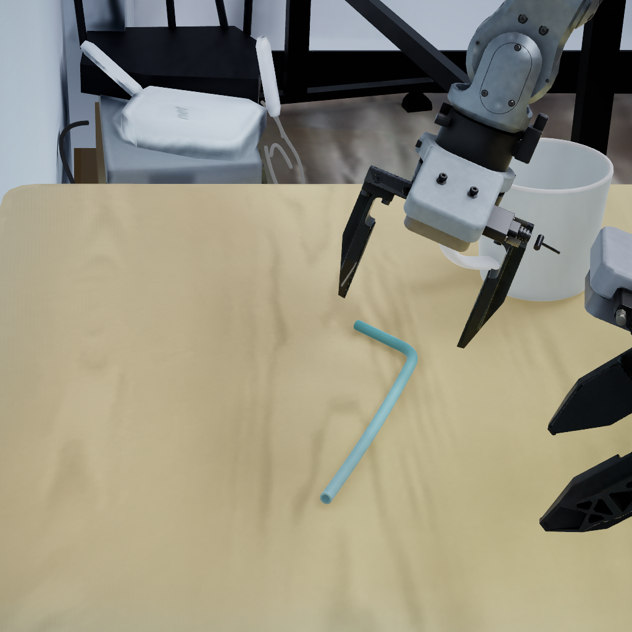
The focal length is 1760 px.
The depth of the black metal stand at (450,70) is 2.64 m.
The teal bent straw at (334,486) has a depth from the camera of 1.03 m.
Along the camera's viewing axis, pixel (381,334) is 1.19 m out.
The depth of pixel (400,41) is 2.82 m.
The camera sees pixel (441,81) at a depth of 2.68 m.
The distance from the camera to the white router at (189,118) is 2.41 m.
